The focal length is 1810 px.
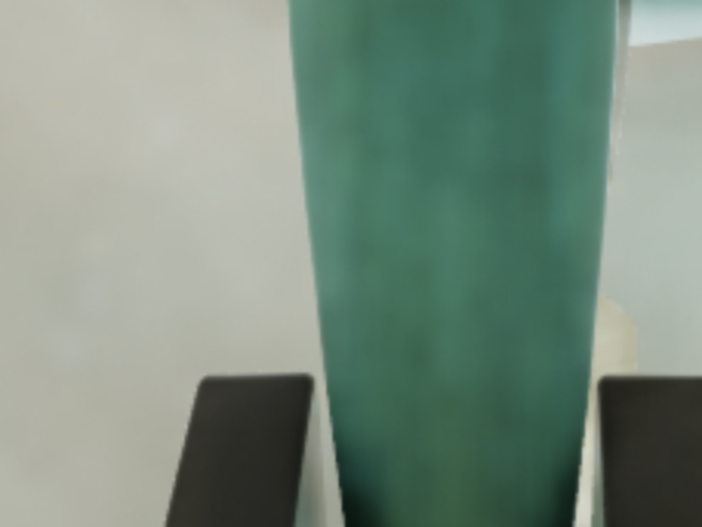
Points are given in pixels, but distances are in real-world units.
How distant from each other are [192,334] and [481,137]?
11.0 cm

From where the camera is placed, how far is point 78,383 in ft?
0.614

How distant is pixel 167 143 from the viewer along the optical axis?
0.195m

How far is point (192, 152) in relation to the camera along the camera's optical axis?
0.197 m

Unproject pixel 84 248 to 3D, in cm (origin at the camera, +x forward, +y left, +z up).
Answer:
(18.8, 2.7, 0.2)

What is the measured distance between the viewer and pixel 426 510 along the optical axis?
0.340 feet

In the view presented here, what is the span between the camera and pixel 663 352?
0.216 m

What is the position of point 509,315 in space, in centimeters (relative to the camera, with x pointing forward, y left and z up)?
(9.5, -0.8, -0.3)

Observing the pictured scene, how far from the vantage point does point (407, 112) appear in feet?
0.292

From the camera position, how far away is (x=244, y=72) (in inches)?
7.95

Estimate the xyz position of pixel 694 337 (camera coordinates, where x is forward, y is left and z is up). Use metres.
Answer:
(0.217, -0.042, -0.009)

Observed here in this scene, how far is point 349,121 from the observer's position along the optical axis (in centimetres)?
9.0

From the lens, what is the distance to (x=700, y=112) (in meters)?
0.222
